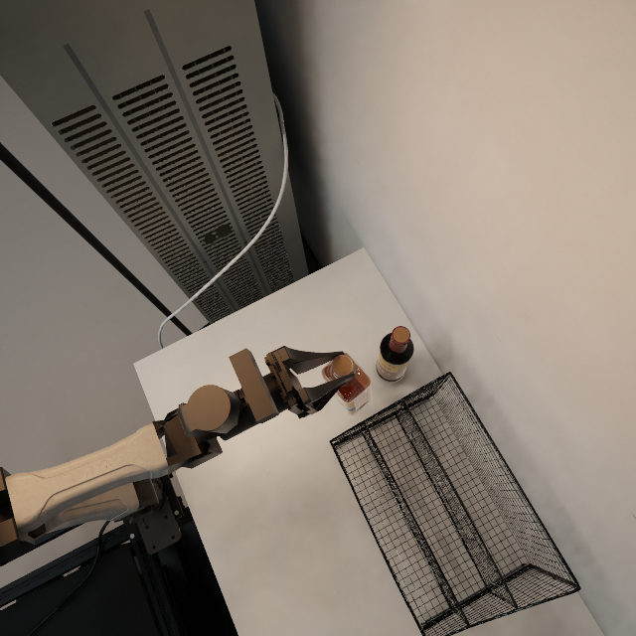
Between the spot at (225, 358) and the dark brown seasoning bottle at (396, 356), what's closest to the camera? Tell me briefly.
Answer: Looks like the dark brown seasoning bottle at (396, 356).
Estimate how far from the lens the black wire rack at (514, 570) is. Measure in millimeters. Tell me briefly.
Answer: Estimated at 929 mm.
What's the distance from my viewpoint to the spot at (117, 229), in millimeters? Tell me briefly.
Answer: Roughly 2104 mm from the viewpoint.
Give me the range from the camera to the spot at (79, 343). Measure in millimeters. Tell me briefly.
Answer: Roughly 1946 mm from the viewpoint.
